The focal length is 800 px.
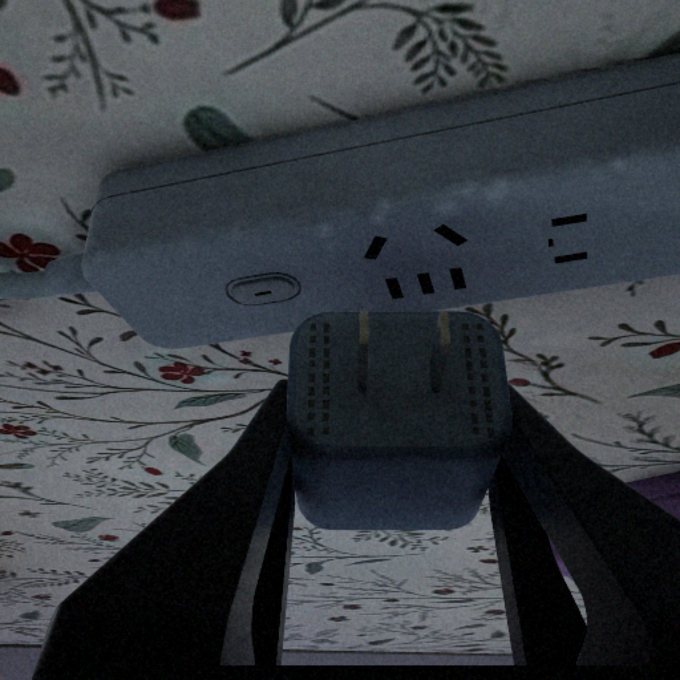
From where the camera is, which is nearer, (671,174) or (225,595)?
(225,595)

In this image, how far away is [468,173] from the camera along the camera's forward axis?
0.160 meters

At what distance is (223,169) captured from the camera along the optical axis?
0.179 meters

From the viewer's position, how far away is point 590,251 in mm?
174

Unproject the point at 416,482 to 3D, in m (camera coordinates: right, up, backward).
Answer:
(0.014, -0.025, -0.141)

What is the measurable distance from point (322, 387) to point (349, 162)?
0.184ft

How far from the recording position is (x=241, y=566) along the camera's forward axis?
94 millimetres

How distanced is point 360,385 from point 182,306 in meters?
0.072

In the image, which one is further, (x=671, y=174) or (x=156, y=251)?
(x=156, y=251)

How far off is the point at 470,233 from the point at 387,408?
0.169 ft

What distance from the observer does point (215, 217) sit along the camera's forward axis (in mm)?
172

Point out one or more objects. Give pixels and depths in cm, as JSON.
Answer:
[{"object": "blue-grey power strip", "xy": [280, 213], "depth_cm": 16.8}, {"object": "light blue plug", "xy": [381, 437], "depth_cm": 13.3}]

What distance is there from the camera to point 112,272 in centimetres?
18.1

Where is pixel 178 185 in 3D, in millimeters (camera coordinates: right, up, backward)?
(-36, 35, -181)

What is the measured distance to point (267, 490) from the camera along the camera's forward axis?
0.113 meters

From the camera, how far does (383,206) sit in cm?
16.2

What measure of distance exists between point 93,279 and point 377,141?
72 mm
